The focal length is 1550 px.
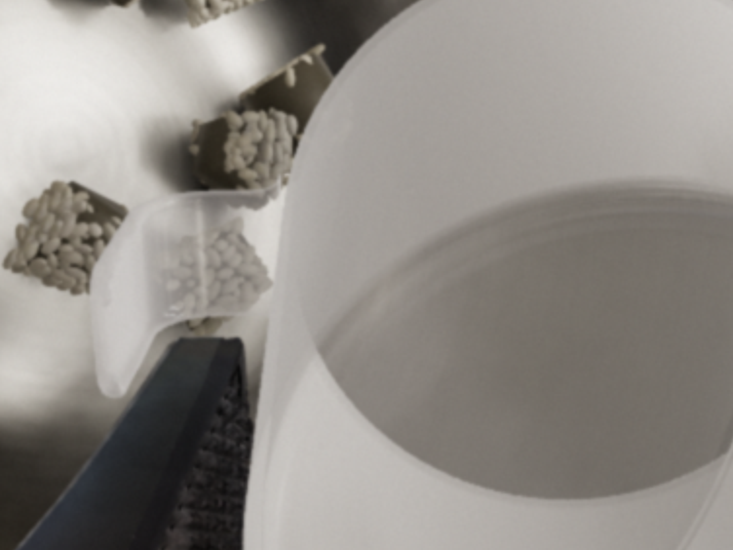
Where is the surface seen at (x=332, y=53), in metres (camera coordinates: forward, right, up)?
(0.341, -0.007, 0.048)

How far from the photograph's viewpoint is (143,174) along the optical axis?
314mm

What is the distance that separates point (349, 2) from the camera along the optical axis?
341 millimetres

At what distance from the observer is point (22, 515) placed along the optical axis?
0.283 metres

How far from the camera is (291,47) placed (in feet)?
1.111

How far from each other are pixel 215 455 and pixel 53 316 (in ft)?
0.594

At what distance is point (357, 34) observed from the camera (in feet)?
1.121

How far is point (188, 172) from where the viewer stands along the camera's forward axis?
32.1 cm

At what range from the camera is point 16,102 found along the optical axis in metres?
0.300

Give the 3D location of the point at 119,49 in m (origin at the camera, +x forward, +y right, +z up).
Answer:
(0.315, -0.049, 0.045)

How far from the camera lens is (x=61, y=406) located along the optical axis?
29.8cm
